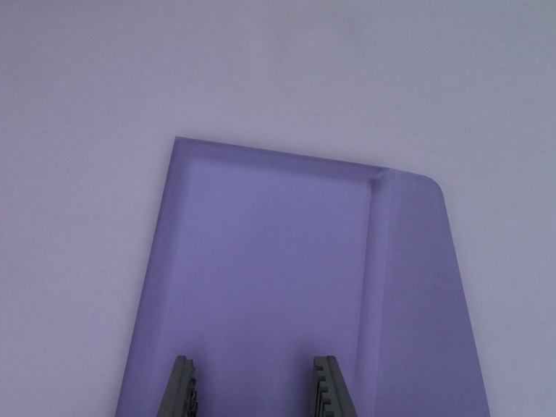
[request] Check whether the spot at pixel (x=210, y=155) lies at a greater depth than the spot at pixel (x=245, y=413). Return a boolean.
[reply] true
[request] I'd like the distance from the camera to the spot at pixel (x=275, y=303). No need to be exact.
[reply] 6 inches
[request] depth from camera for the spot at pixel (x=188, y=368)
No need to be exact.
[reply] 4 inches
[request] Can you tell how far the spot at pixel (x=263, y=339) is from the camera? No need to be exact.
[reply] 6 inches
